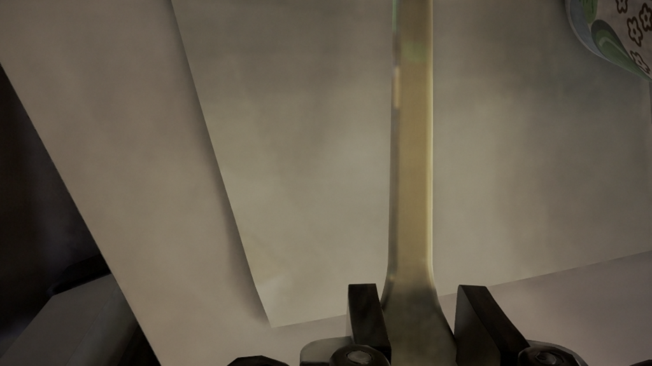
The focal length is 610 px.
What is the depth value of the surface at (152, 283) (centimeters)? A rough figure will do. Number only.
28

Looking at this photo, what's the depth of the cream plastic spoon at (412, 60) (centimeters)? A rough figure will do. Number only.
17

Would you say the surface at (249, 277) sits under 18 centimeters away from the camera? Write 1 for yes and 0 for no.
0

Depth reading at the surface at (88, 35) (centimeters)? A rough figure will do. Number only.
24

